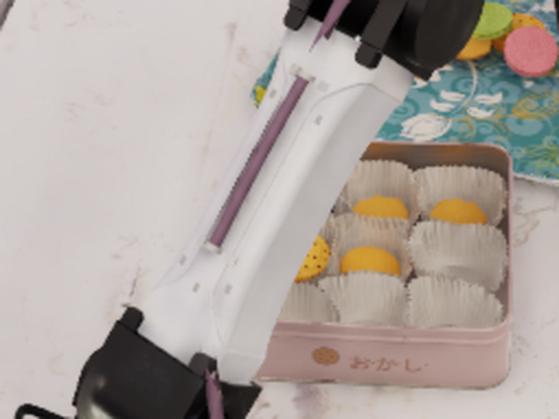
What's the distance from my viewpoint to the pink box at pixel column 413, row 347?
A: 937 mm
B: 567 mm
A
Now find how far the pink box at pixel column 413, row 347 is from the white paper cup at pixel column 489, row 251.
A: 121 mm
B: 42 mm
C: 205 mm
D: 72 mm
A
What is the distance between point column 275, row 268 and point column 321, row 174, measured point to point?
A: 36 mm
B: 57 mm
B
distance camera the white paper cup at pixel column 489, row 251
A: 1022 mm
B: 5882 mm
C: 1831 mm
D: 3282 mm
A
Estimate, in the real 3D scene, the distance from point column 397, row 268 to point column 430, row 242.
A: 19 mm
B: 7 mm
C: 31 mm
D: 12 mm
C
